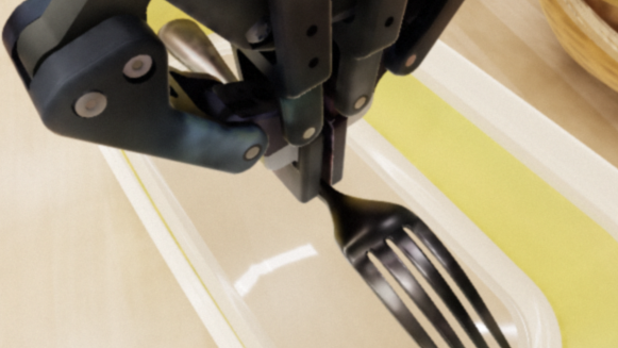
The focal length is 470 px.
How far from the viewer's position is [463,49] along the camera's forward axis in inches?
10.64

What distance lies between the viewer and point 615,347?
141 millimetres

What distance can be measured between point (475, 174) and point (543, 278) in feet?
0.142

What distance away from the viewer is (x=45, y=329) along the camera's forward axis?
17.3 cm

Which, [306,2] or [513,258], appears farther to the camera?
[513,258]

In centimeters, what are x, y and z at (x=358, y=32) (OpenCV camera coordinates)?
(1.2, -3.3, 11.0)

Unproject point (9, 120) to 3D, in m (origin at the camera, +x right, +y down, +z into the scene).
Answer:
(-0.154, -0.027, 0.231)

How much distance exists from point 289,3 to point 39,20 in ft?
0.145

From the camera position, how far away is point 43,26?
78 mm

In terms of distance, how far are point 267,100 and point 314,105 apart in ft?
0.043

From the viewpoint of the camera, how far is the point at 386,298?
0.449ft

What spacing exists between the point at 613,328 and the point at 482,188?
5.8 cm

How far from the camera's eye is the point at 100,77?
7.4cm

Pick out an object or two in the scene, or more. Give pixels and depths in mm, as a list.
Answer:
- wicker basket [604,64]: 213 mm
- metal fork [360,224]: 149 mm

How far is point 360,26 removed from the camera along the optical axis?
108 mm

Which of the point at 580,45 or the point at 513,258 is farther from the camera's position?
the point at 580,45

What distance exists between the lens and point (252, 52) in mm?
112

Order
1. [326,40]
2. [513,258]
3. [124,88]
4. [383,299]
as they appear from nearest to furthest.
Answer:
[124,88]
[326,40]
[383,299]
[513,258]
